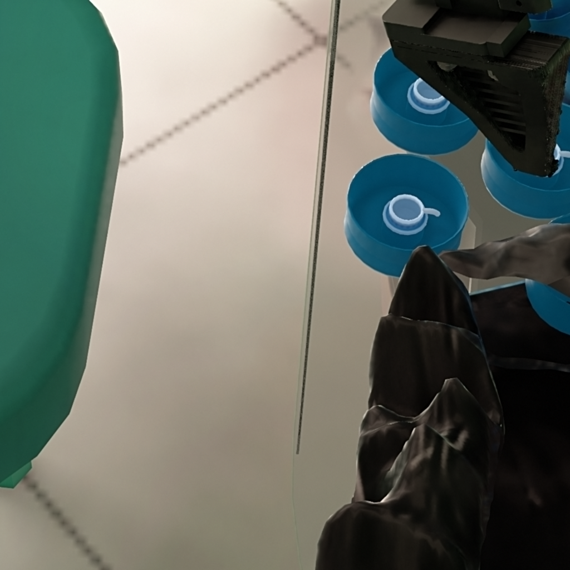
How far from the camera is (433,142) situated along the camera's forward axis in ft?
3.33

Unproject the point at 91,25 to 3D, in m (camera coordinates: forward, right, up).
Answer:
(1.083, -0.100, 0.133)

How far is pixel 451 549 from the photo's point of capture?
79.9 cm

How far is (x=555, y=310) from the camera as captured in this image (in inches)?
37.83

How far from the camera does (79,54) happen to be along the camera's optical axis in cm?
106.9

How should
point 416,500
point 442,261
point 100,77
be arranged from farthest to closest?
1. point 100,77
2. point 442,261
3. point 416,500

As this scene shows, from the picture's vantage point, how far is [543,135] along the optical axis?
779 millimetres

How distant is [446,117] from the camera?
103.9 cm

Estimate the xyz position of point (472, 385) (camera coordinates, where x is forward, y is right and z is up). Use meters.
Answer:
(0.887, 0.079, -0.042)

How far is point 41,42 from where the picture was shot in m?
1.07

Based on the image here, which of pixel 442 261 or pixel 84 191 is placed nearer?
pixel 442 261

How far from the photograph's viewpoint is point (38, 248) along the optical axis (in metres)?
1.00

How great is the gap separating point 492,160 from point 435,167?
0.089 feet

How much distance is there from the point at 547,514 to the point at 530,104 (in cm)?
22.8

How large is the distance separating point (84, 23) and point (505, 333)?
28.1cm

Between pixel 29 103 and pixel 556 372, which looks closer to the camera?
pixel 556 372

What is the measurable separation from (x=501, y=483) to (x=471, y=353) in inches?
2.82
